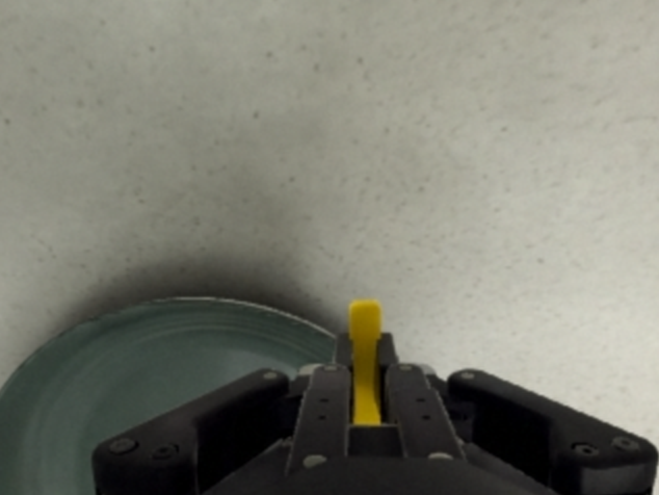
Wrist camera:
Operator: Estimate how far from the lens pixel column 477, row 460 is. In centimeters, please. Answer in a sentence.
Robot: I'd say 10.6cm.
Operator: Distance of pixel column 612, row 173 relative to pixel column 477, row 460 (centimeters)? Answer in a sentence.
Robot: It comes to 19.1cm.
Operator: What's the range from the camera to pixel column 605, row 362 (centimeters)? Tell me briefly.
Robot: 25.8cm.
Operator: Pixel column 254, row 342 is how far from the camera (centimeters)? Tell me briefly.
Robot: Somewhere near 26.4cm.
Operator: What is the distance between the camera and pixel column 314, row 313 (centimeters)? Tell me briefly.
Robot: Estimated at 26.5cm.
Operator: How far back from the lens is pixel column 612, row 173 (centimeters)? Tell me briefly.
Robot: Depth: 24.1cm.
